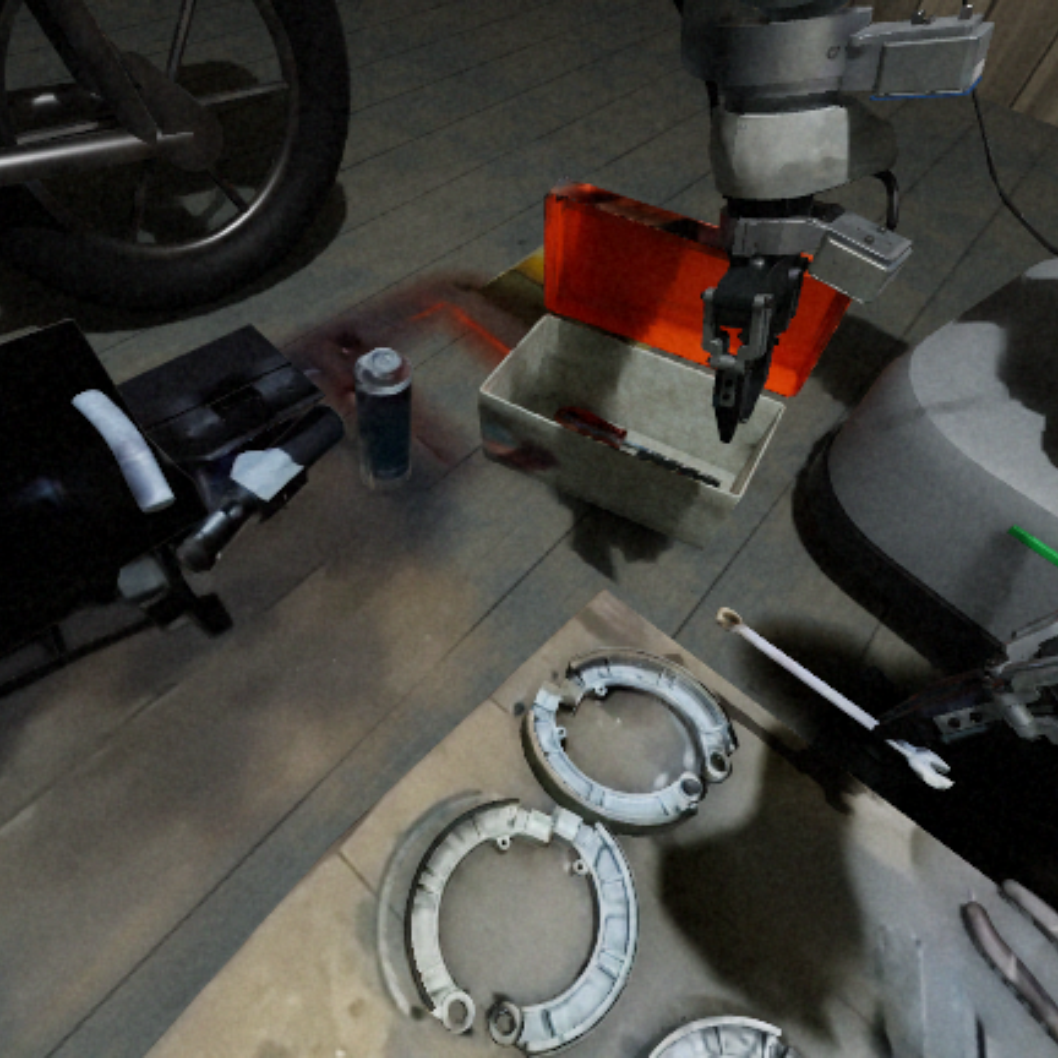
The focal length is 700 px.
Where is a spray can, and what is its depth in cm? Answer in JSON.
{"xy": [375, 427], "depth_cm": 82.9}
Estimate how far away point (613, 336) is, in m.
0.945
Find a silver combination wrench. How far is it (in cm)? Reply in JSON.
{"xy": [728, 625], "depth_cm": 42.3}
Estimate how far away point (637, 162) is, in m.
1.587
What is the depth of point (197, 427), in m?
0.873
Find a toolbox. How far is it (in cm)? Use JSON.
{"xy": [652, 290], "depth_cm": 88.9}
